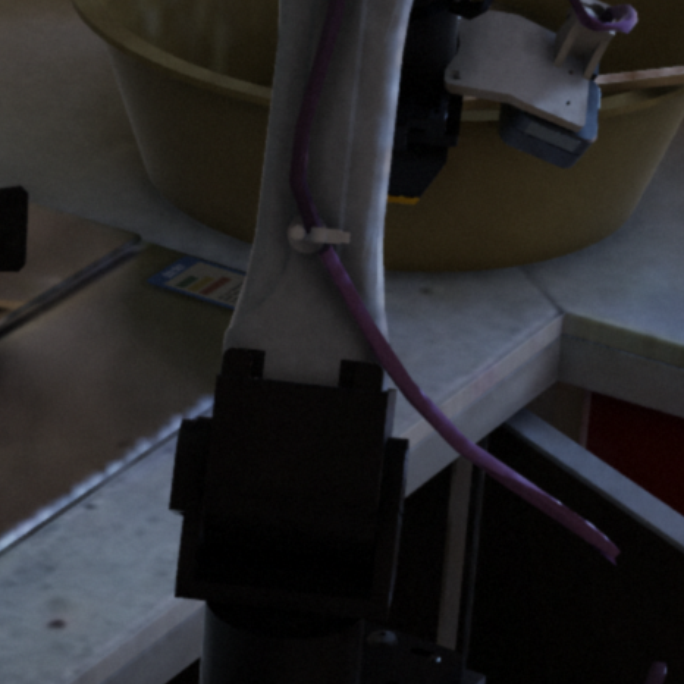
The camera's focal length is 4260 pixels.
**Tell me how far into the scene pixel (190, 71) sits, measured from the camera.**
2.1m

**Give the depth of pixel (259, 468) relative to the camera.**
1.6m

**How much is the distance from pixel (329, 77) to pixel (517, 282)?**
0.5m

**I'd like to know the distance between pixel (279, 278) and pixel (204, 366).**
0.4m

**I'd like the distance from the camera to pixel (279, 278).**
1.6m

**Who's farther from the camera here, pixel (248, 379) or pixel (517, 282)?**
pixel (517, 282)

**Checking: how far is pixel (329, 77) from my camera right now?**
1.6m

**How far off is pixel (204, 366) from whoever took this picture?**
2.0m

